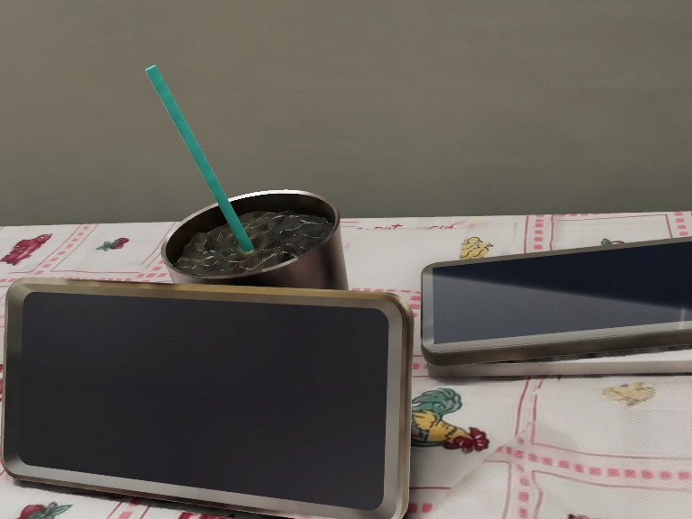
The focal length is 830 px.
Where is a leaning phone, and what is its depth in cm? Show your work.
Location: (179, 354)
Endpoints: (202, 505), (211, 284)
Apparent size = √((211 - 202)² + (505 - 284)²) = 221 px
Physical size ≈ 8.6 cm
Depth = focal length × physical size / apparent size = 830 × 8.6 / 221 = 32.3 cm
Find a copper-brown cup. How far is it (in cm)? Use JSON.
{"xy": [284, 239], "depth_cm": 37.2}
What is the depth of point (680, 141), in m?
0.462
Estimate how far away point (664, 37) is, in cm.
43.6
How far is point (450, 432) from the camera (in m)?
0.339
